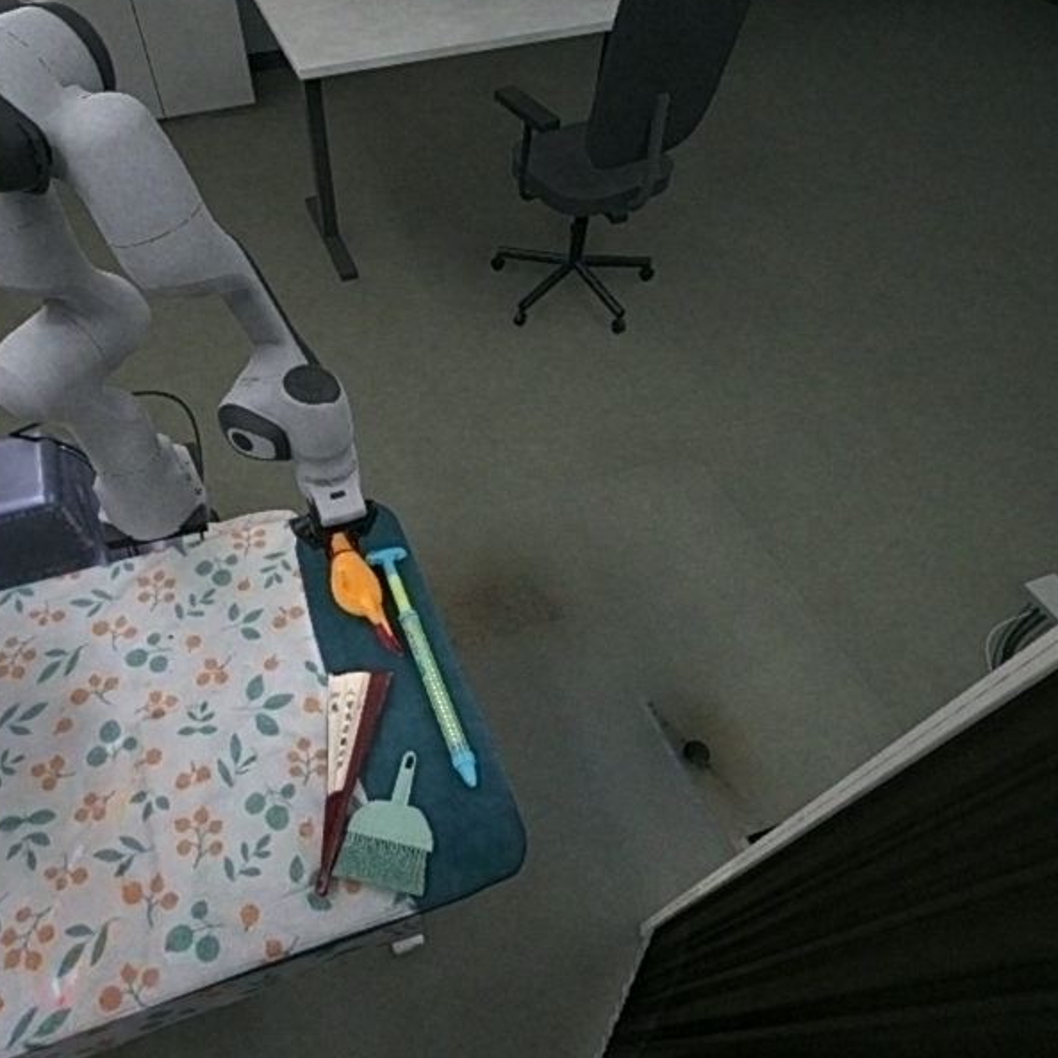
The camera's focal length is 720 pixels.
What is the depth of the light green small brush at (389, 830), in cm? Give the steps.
Physical span ≈ 18.9 cm
Edge pixels: (377, 884), (409, 751)
Apparent span = √((409 - 377)² + (884 - 751)²) = 137 px
Distance from the camera = focal length · physical span / apparent span = 720 · 18.9 / 137 = 99.3 cm
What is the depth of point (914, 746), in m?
0.673
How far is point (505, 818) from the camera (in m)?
0.995
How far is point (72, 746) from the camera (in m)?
1.053
